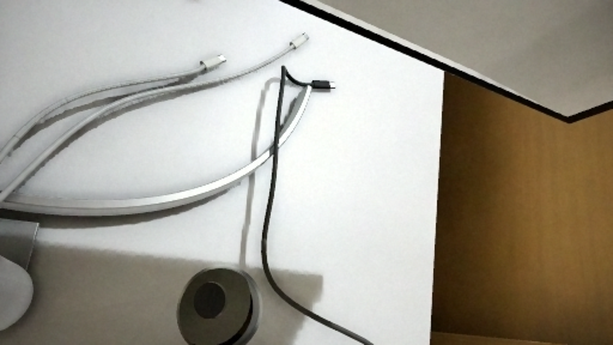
The image puts the spot at pixel 125,187 at a depth of 29 centimeters.
In this image, the depth of the white cable at 301,38 is roughly 41 centimeters.
As the crow flies, the black cable at 266,224 to the white cable at 301,38 is 22 centimeters.
Of the pair the spot at pixel 420,189 and the spot at pixel 121,78, the one farther out is the spot at pixel 420,189.
The direct distance between the spot at pixel 125,187 and the spot at pixel 86,216 works out to 3 centimeters.
Of the black cable at 266,224 and the spot at pixel 570,297, the one sitting further away is the spot at pixel 570,297.
